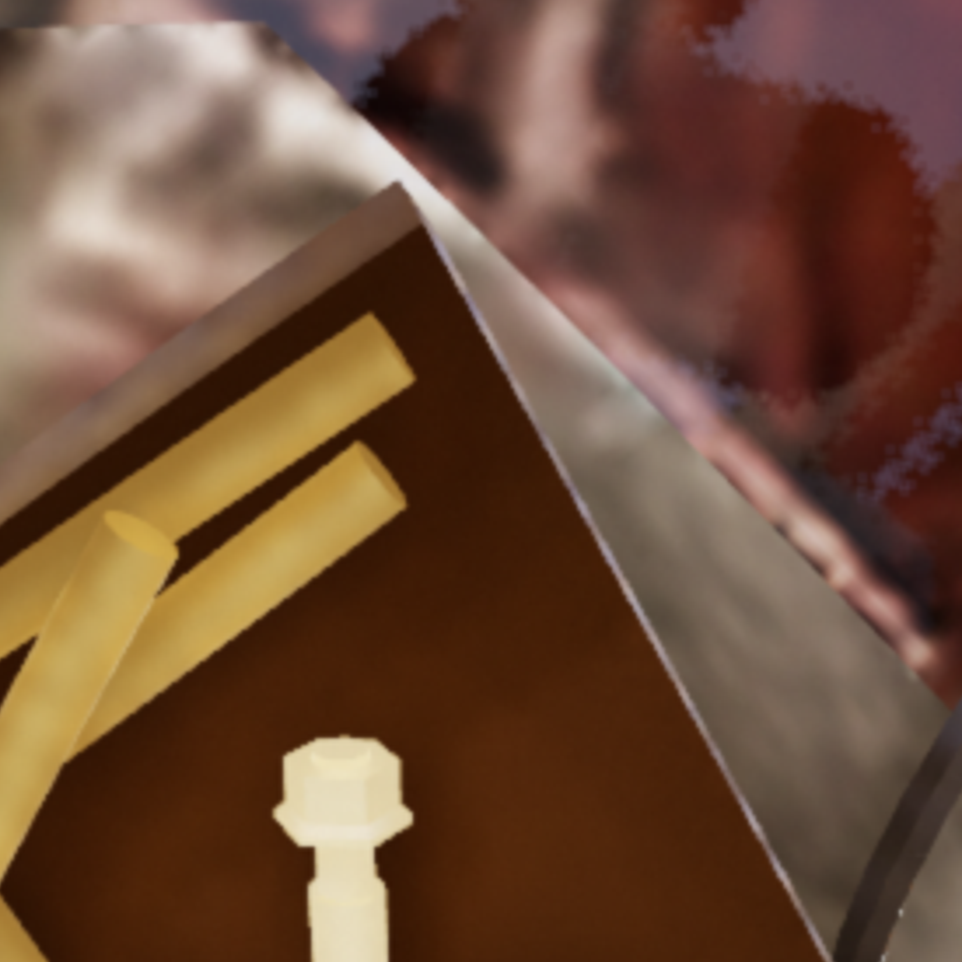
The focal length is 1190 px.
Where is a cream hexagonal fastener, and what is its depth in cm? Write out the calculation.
Pixel: (316, 813)
Edge pixels: (283, 790), (398, 798)
Size in the image = √((398 - 283)² + (798 - 790)²) = 115 px
Actual size ≈ 1.1 cm
Distance = focal length × actual size / size in the image = 1190 × 1.1 / 115 = 11.4 cm
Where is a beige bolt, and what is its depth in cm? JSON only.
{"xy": [355, 928], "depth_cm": 11.0}
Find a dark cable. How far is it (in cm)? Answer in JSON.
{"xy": [925, 802], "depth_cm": 12.1}
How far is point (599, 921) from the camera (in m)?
0.12
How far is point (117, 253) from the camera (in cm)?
12.7
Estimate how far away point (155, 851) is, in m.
0.12
